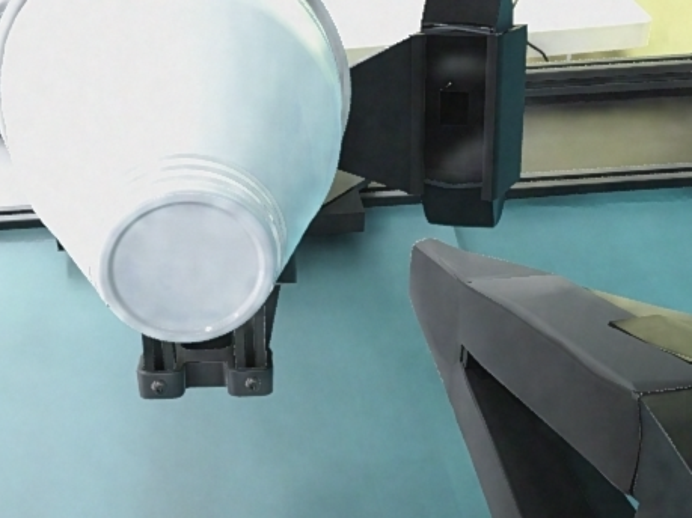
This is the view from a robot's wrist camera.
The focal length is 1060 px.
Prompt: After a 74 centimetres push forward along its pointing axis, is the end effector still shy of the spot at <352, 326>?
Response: No

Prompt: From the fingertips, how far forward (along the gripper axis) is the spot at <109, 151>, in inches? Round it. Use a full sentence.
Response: Only counting the approach direction, the spot at <109, 151> is forward of the fingertip plane by 1 inch.

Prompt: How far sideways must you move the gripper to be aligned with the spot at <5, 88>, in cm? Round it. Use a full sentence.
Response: Laterally, the spot at <5, 88> lies away from the gripper tips by 4 centimetres to the left.

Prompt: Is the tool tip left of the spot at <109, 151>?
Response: No

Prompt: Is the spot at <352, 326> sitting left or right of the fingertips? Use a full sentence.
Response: Compared with the jaws, the spot at <352, 326> is off to the right.

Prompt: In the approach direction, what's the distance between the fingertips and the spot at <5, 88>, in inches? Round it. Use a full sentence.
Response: The axial distance from the jaws to the spot at <5, 88> is 3 inches.

